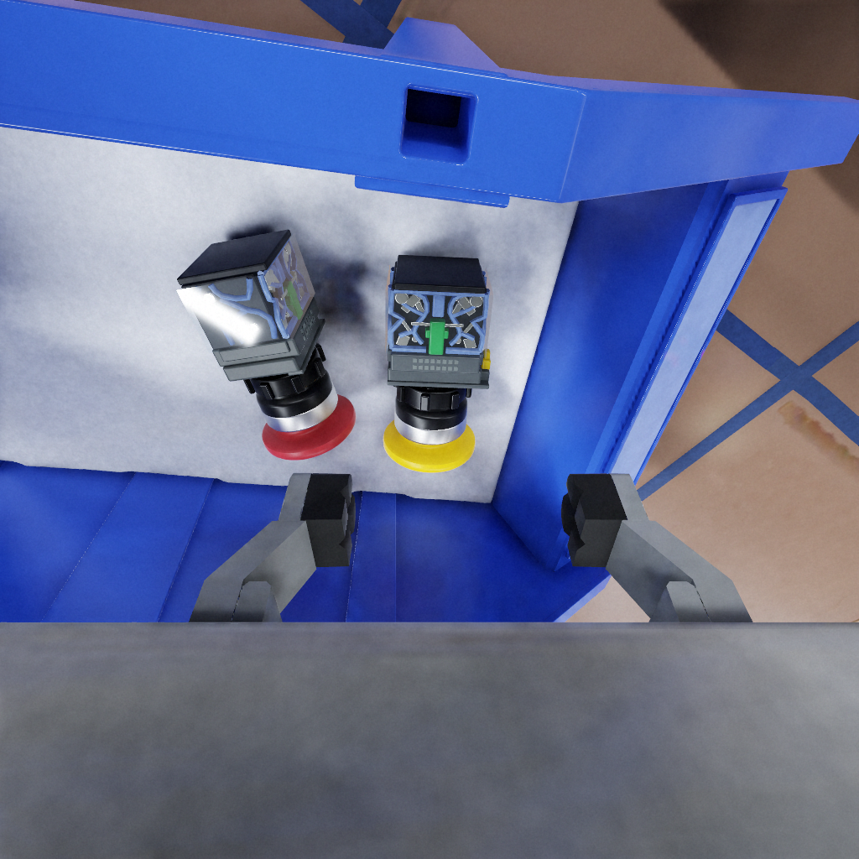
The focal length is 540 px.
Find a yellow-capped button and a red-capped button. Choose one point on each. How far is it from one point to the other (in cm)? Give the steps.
Yellow-capped button: at (424, 340), depth ≈ 18.8 cm
Red-capped button: at (264, 346), depth ≈ 18.1 cm
Offset in the image plane ≈ 5.3 cm
Depth offset = 18.8 - 18.1 = 0.7 cm
Straight-line distance = √(offset in the image plane² + depth offset²) = √(5.3² + 0.7²) = 5.3 cm
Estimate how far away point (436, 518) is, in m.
0.269
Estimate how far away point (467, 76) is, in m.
0.068
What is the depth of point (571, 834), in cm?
7.0
